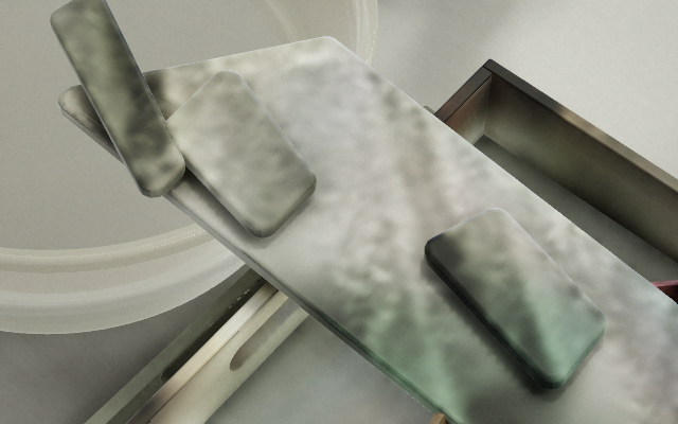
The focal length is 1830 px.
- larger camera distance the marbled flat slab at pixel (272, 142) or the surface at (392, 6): surface at (392, 6)
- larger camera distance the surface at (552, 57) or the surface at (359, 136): surface at (552, 57)
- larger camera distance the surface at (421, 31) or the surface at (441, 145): surface at (421, 31)
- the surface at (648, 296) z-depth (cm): 64.6
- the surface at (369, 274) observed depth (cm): 65.0
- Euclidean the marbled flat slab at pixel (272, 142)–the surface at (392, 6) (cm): 19.1
